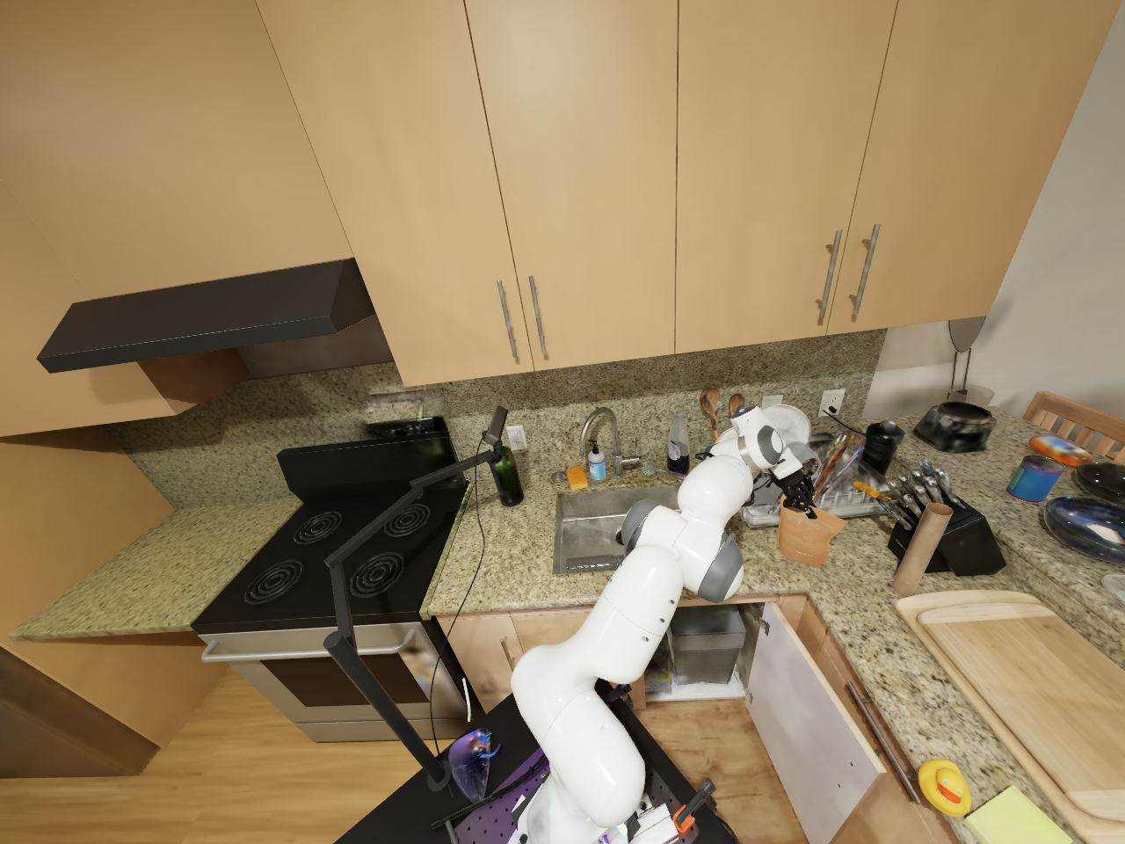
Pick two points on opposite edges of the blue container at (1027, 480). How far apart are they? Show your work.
Physical size ~ 13.2 cm
Edges: (1022, 501), (1048, 457)
Apparent size = sqrt((1048 - 1022)**2 + (501 - 457)**2) = 51 px
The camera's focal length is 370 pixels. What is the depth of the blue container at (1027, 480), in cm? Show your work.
Depth = focal length * physical size / apparent size = 370 * 13.2 / 51 = 95.8 cm
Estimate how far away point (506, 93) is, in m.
0.747
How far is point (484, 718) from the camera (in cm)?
93.8
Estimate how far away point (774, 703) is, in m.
1.166
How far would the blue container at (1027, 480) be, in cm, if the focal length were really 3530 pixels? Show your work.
Depth = focal length * physical size / apparent size = 3530 * 13.2 / 51 = 913.6 cm
